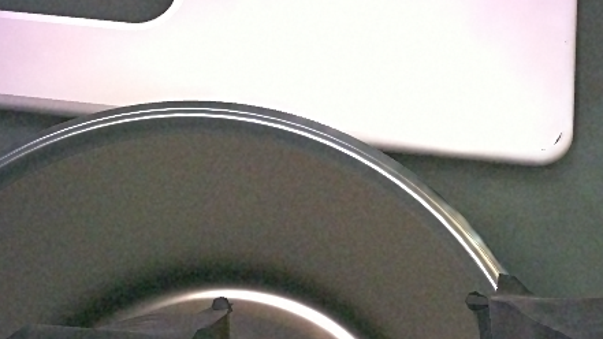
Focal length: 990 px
### Compute the depth of the surface at (26,118) in camera coordinates. Use cm. Roughly is fine.
Approx. 23 centimeters.

### Tell me how far into the scene the surface at (497,312) sits, measured from the camera. Use cm. Roughly is fine.
Approx. 9 centimeters.

### Estimate the camera's range to the surface at (369,45). Use cm. Roughly is fine.
Approx. 23 centimeters.

### What distance separates the surface at (460,335) from the camera? Use cm. Roughly is fine.
Approx. 18 centimeters.

### In the actual world, the surface at (460,335) is how far from the surface at (369,45)? Use cm. Roughly is fine.
Approx. 8 centimeters.

### The surface at (255,70): less than 10 centimeters from camera?
No.

